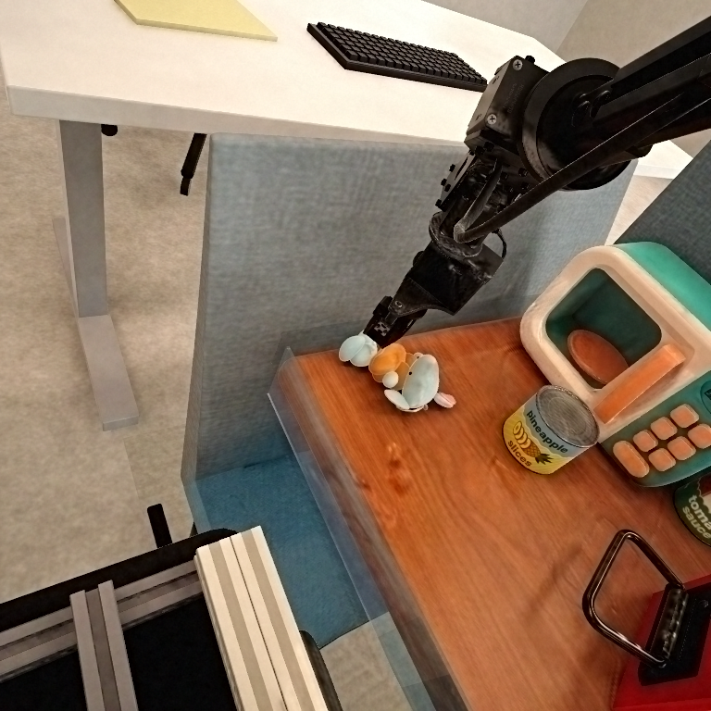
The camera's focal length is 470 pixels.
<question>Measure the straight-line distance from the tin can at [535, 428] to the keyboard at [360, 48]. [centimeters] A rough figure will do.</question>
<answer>68</answer>
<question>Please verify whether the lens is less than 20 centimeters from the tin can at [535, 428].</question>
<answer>No</answer>
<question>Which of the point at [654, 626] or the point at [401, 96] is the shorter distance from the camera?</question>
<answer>point at [654, 626]</answer>
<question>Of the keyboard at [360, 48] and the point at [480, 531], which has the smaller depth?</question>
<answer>point at [480, 531]</answer>
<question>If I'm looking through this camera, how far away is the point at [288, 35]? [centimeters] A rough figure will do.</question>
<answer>74</answer>
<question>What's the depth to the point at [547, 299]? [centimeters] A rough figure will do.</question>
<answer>50</answer>
